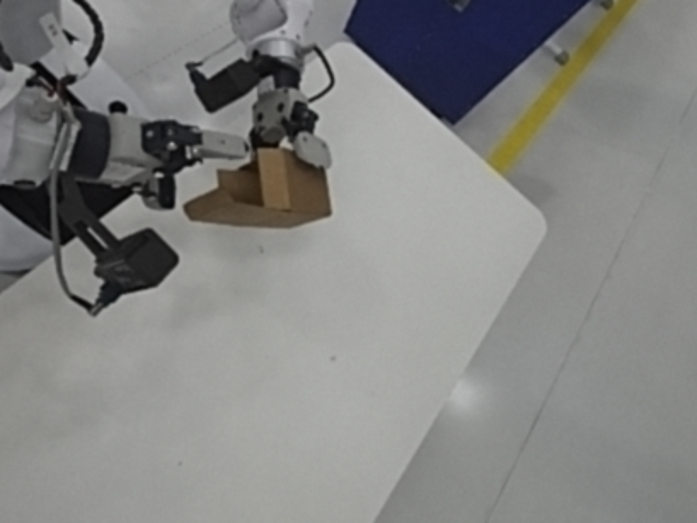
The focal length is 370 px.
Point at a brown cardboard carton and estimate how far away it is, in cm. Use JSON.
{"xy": [285, 183], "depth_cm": 41.6}
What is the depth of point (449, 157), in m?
0.78
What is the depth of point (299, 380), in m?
0.57
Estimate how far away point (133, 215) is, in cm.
59.3
